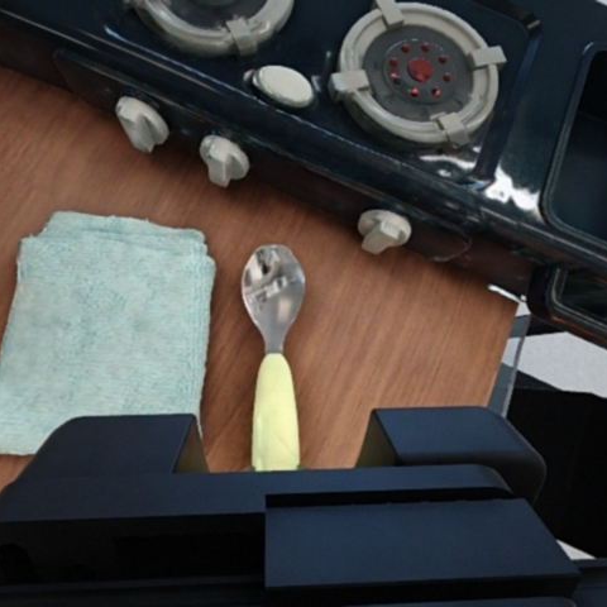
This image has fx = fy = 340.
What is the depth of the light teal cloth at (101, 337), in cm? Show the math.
Physical size ≈ 9.8 cm
Endpoints: (5, 330), (207, 346)
Apparent size = √((207 - 5)² + (346 - 330)²) = 203 px
Depth = focal length × physical size / apparent size = 340 × 9.8 / 203 = 16.4 cm
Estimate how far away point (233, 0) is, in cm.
16.5
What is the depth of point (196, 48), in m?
0.161
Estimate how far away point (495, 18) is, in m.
0.180
